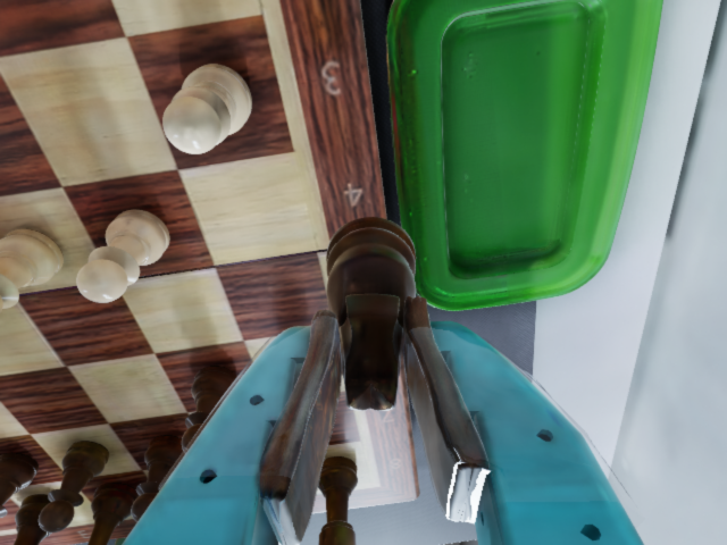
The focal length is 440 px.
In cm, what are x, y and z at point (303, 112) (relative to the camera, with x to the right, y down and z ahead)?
(-1.4, -3.9, 10.7)

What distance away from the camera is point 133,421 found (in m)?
0.165

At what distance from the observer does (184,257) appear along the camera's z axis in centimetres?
12.7

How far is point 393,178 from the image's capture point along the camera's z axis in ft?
0.482

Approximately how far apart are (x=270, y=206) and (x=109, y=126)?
0.042m

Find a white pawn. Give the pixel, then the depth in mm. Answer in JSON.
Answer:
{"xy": [105, 282], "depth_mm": 98}

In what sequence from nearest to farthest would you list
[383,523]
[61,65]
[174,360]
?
[61,65] → [174,360] → [383,523]

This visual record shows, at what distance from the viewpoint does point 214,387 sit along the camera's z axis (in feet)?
0.478

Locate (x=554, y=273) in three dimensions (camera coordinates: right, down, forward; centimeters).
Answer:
(7.0, 0.0, 16.2)

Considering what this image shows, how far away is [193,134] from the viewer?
80 mm

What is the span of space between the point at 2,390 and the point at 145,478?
65 mm

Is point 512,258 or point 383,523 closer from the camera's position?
point 512,258

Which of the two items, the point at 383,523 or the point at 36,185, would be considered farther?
the point at 383,523

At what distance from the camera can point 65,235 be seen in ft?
0.399

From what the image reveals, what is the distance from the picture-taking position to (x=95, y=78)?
0.101 meters

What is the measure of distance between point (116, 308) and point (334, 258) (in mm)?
88

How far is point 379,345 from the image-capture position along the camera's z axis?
0.213 feet
